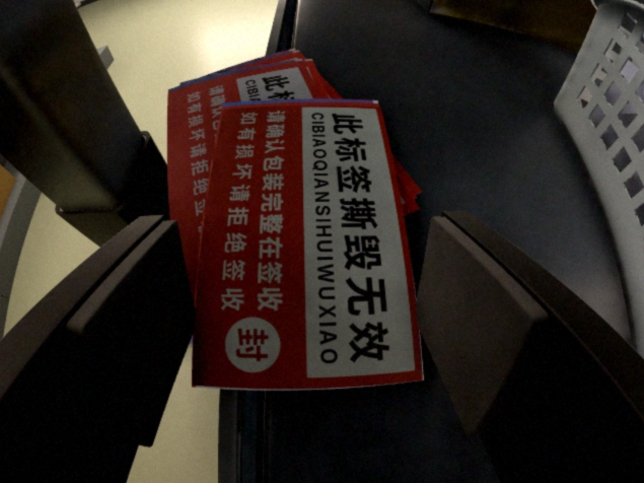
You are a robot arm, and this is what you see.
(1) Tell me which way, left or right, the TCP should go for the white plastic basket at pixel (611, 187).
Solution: right
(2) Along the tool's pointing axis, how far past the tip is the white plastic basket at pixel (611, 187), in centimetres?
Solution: Estimated 2.6 cm.
